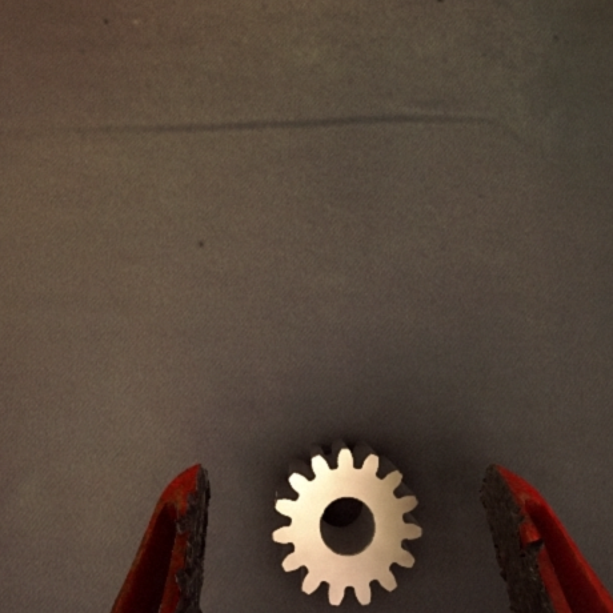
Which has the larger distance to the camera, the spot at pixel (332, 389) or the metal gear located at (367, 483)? the spot at pixel (332, 389)
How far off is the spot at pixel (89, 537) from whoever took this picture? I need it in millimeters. 160 mm
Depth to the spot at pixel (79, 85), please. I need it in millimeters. 181 mm
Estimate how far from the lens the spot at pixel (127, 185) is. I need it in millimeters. 176 mm
